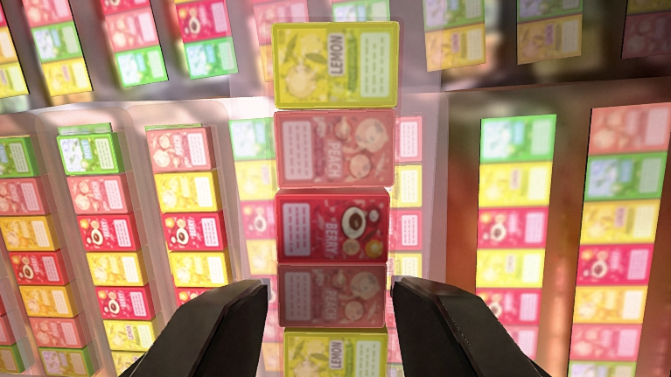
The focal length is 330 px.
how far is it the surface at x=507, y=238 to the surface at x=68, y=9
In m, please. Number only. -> 0.229
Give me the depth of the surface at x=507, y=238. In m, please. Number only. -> 0.130
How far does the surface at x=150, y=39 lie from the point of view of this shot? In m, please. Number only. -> 0.163
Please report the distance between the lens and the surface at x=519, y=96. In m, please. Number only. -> 0.118
